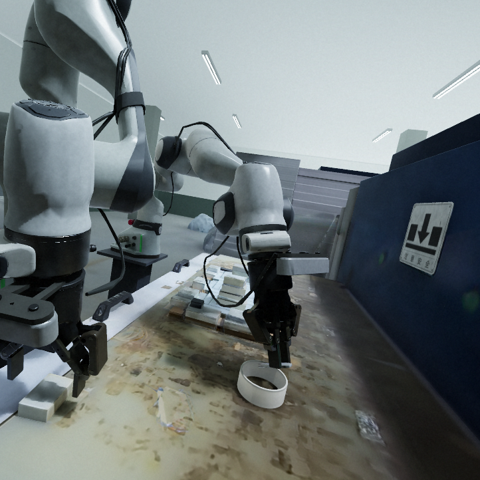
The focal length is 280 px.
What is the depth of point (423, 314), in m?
0.68
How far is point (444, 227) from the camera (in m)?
0.66
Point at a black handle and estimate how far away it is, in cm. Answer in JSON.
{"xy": [106, 306], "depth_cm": 65.4}
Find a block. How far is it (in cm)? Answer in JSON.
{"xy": [40, 398], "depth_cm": 36.3}
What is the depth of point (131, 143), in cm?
39.2
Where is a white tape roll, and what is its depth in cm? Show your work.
Location: (268, 402)
Edges: (238, 378), (286, 389)
Apparent size = √((286 - 238)² + (389 - 378)²) = 49 px
Actual size ≈ 7.9 cm
Depth = focal length × actual size / apparent size = 280 × 7.9 / 49 = 45.1 cm
